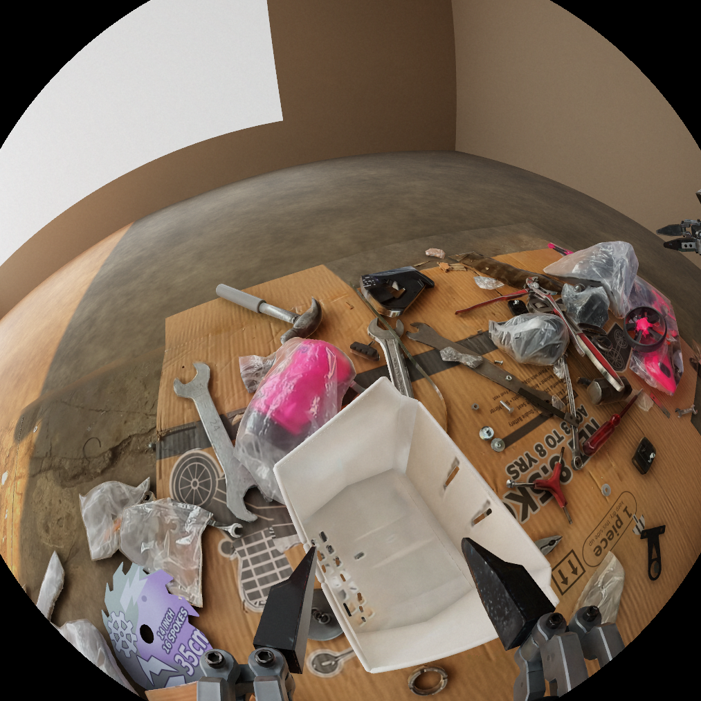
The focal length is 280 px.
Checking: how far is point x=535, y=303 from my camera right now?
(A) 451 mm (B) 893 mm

(A) 451 mm

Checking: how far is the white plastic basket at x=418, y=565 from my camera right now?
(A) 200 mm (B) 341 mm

(A) 200 mm

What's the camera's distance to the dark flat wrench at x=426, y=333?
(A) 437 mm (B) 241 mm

(A) 437 mm

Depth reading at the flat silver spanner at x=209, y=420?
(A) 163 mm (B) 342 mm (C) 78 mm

(B) 342 mm

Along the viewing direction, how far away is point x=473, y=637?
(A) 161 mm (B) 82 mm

(B) 82 mm

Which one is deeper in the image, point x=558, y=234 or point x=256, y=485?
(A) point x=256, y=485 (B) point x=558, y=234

(B) point x=558, y=234

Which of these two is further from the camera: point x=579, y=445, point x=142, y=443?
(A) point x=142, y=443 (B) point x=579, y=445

(A) point x=142, y=443

